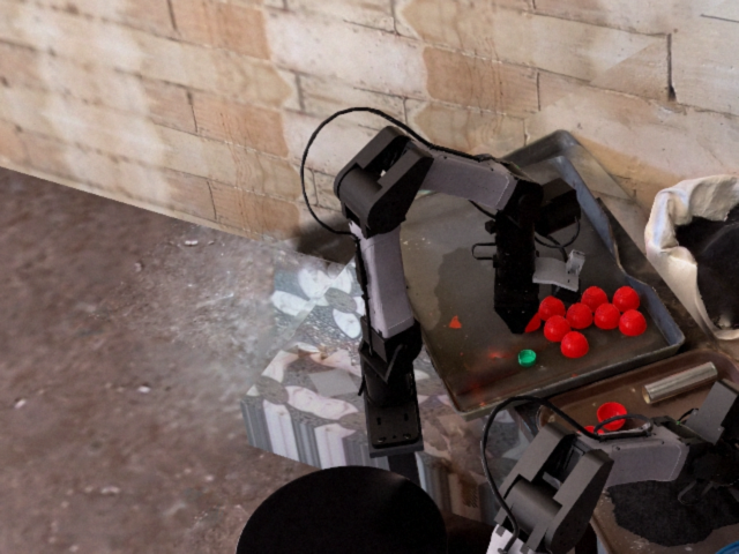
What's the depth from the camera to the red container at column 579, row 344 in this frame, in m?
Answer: 2.42
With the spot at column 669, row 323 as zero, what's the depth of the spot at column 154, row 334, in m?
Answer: 0.80
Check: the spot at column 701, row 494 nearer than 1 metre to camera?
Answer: no
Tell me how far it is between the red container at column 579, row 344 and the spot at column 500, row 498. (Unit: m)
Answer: 0.71
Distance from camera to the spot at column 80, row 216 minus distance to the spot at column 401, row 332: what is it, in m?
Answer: 1.22
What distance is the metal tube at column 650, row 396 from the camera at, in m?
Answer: 2.33
